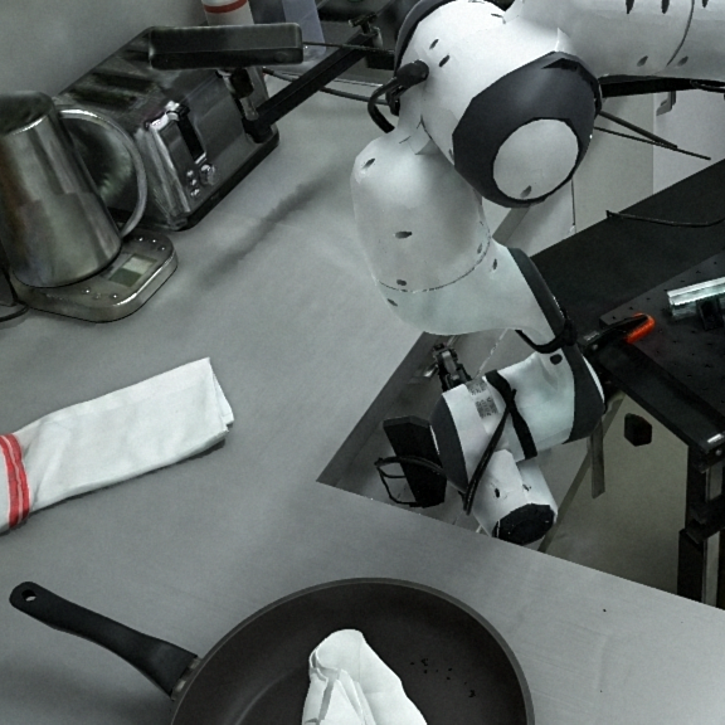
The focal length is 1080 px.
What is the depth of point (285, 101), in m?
1.350
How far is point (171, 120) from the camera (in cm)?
147.4
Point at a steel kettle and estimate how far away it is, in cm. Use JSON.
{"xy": [33, 179], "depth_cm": 134.9}
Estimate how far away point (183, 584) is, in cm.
109.7
